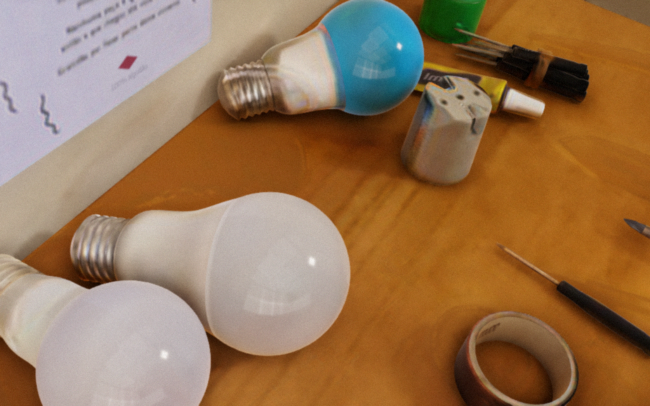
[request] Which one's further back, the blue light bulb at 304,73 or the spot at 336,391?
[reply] The blue light bulb at 304,73
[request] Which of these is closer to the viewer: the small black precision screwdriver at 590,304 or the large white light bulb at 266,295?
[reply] The large white light bulb
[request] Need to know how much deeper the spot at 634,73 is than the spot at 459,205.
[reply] ~10.1 cm
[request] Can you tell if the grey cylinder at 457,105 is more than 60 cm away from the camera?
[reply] No
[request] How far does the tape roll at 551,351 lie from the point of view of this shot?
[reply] ~26.8 cm
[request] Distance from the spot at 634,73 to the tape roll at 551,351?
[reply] ~24.0 cm
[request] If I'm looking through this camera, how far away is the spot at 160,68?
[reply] ~29.0 cm
